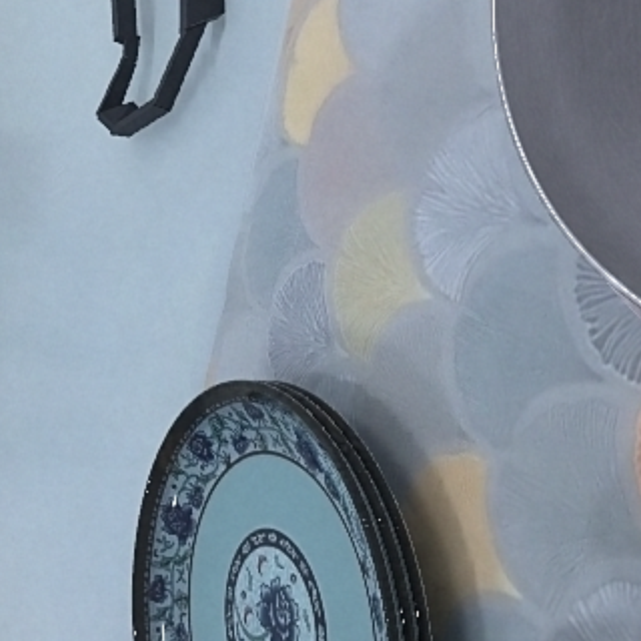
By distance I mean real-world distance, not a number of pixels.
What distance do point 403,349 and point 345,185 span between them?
7.1cm

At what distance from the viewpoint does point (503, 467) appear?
234mm

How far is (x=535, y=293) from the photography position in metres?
0.229

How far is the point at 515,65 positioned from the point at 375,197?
0.158 meters

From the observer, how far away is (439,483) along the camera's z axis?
0.837 feet

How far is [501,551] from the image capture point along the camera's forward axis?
9.16 inches

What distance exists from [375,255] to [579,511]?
11.7 centimetres

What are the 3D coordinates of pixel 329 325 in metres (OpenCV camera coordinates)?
(0.004, 0.002, 0.309)

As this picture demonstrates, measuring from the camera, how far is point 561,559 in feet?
0.706

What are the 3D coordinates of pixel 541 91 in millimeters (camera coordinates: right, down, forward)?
(37, -38, 137)

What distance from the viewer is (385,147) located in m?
0.288

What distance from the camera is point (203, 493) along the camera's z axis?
343 millimetres

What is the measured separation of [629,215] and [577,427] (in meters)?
0.094

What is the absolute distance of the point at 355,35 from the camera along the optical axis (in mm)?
307

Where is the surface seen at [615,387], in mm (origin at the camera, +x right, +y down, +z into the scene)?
(76, 17, 205)

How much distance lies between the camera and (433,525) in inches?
10.09
